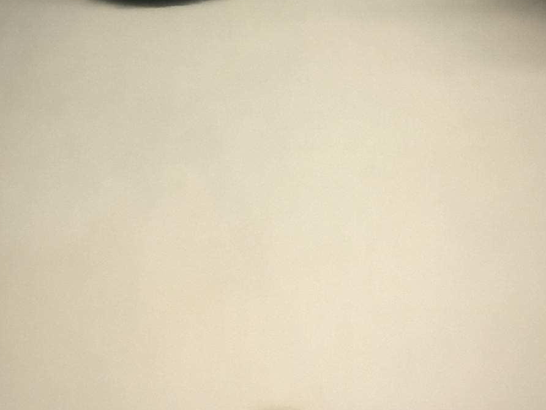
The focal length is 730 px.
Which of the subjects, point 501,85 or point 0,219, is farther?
point 501,85

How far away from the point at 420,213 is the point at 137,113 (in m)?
0.100

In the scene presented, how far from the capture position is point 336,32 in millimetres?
273

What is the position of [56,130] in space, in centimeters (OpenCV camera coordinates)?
(-7.3, -2.5, 24.4)

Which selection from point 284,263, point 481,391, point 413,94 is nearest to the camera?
point 481,391

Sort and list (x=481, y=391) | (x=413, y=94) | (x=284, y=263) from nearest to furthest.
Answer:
(x=481, y=391)
(x=284, y=263)
(x=413, y=94)

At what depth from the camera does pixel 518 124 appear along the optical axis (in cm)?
24.7

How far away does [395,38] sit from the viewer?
27.1 cm

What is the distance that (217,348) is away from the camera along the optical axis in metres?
0.199

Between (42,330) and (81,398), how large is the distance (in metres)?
0.024

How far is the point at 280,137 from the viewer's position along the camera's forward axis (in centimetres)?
24.3

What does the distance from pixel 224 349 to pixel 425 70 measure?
12.6cm

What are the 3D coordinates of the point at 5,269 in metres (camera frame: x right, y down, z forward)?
(-0.078, 0.019, 0.213)

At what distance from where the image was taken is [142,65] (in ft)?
0.861

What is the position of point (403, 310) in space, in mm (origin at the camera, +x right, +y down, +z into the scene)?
(37, 30, 206)

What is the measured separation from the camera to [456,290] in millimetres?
210

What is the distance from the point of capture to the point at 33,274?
0.212 meters

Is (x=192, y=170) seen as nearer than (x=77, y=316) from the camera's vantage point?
No

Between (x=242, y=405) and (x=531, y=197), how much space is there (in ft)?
0.365

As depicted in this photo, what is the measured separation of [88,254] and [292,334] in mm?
65

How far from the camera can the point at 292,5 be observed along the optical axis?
28.1 centimetres

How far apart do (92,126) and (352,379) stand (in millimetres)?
121

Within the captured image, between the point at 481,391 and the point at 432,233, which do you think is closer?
the point at 481,391
